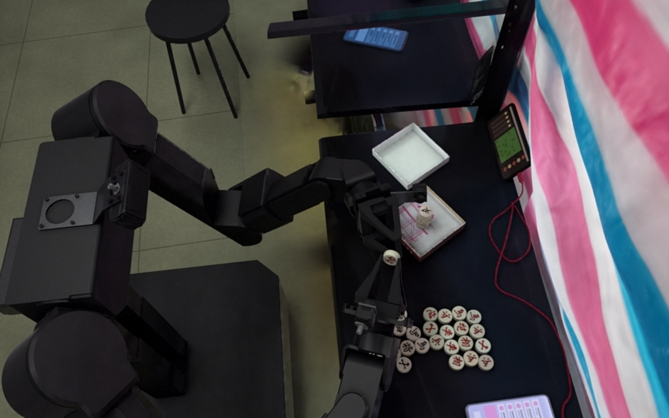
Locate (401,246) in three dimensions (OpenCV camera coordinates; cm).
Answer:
(11.1, 6.3, 90.1)

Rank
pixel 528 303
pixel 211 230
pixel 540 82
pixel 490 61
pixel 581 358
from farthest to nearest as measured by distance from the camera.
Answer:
pixel 211 230 > pixel 490 61 > pixel 528 303 > pixel 540 82 > pixel 581 358

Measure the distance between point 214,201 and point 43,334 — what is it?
20.07 inches

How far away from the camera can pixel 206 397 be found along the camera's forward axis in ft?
4.684

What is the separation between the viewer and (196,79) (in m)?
2.362

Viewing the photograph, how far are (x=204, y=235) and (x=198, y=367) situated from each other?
1.983ft

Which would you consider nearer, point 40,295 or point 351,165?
point 40,295

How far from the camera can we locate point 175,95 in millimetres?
2318

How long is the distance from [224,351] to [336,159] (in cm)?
75.3

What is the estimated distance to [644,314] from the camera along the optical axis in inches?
24.27

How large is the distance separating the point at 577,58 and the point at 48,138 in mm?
2120

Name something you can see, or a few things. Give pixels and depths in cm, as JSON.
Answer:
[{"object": "black phone", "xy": [517, 145], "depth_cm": 113.2}, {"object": "white box lid", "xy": [410, 152], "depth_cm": 119.5}, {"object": "red charging cable", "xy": [513, 204], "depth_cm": 110.3}]

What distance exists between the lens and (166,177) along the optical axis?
0.967 m

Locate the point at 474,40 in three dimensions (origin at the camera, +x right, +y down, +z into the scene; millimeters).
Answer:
(356, -430, 1377)

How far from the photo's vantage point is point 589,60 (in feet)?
2.395

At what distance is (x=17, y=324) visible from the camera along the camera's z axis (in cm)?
182.8

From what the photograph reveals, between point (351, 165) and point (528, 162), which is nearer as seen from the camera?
point (351, 165)

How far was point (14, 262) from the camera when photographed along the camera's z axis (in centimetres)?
71.5
